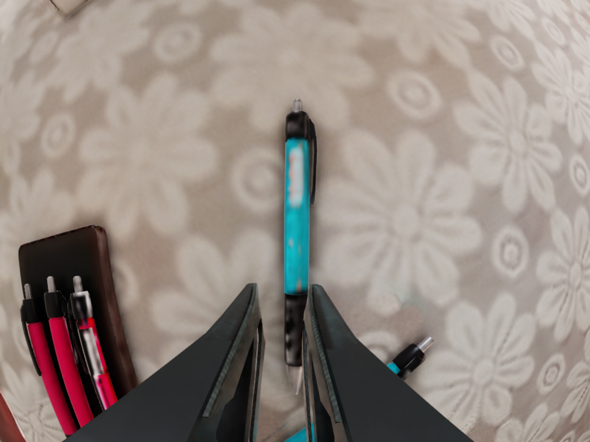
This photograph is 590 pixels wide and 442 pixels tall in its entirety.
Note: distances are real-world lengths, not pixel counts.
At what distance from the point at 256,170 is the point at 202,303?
0.223 feet

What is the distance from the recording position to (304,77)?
14.2 centimetres

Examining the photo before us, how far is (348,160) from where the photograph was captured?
138 mm

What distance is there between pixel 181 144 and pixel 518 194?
0.621ft

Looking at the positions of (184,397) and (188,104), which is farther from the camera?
(188,104)

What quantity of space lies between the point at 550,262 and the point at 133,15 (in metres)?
0.318

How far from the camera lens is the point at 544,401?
125 millimetres

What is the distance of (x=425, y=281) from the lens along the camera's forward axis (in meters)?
0.133

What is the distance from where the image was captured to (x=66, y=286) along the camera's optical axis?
0.403 feet

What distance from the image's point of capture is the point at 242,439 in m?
0.068

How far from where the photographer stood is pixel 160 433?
0.032 meters

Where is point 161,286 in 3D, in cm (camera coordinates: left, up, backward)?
(6.5, -3.2, -13.2)

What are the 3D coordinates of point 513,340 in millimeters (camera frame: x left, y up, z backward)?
(-128, -70, -130)

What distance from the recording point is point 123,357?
12.1 cm

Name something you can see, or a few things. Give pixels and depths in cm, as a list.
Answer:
- red pen [80,302]: 11.3 cm

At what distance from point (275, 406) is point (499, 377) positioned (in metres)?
0.130

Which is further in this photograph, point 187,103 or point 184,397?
point 187,103
